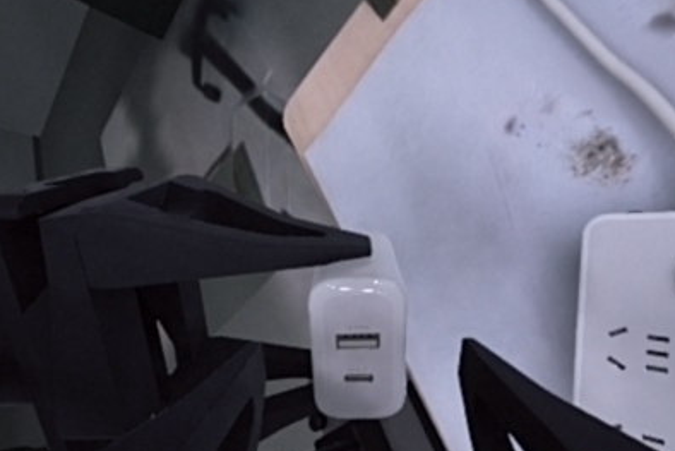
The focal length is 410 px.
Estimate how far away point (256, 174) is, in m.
1.42
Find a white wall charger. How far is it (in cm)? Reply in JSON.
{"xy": [343, 290], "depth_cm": 11.3}
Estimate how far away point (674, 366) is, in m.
0.17
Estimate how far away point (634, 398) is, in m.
0.18
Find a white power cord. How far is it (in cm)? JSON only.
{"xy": [633, 81], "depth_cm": 20.4}
